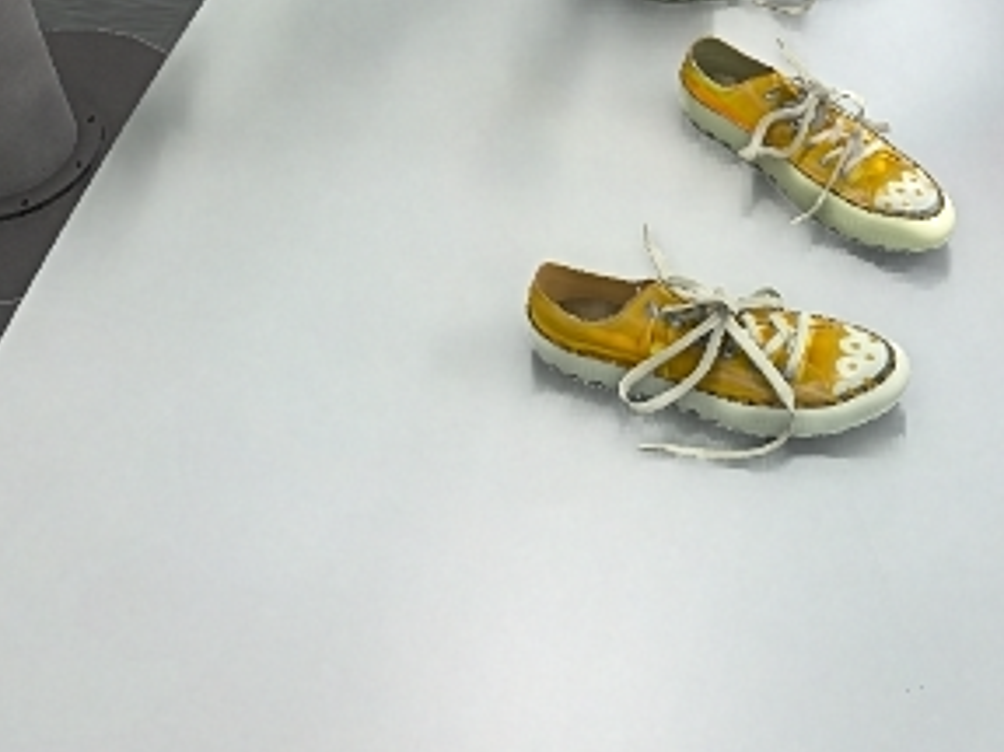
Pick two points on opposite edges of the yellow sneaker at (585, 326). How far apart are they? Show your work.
True size ≈ 9.6 cm
Endpoints: (528, 317), (677, 342)
Apparent size = sqrt((677 - 528)^2 + (342 - 317)^2) = 151 px
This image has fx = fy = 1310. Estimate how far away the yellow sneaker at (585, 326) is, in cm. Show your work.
Distance from the camera = focal length * true size / apparent size = 1310 * 9.6 / 151 = 83.3 cm
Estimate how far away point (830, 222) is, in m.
0.926
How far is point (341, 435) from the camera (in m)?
0.817
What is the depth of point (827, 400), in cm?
79.9
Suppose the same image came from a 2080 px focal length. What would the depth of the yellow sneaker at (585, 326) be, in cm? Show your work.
Distance from the camera = focal length * true size / apparent size = 2080 * 9.6 / 151 = 132.2 cm
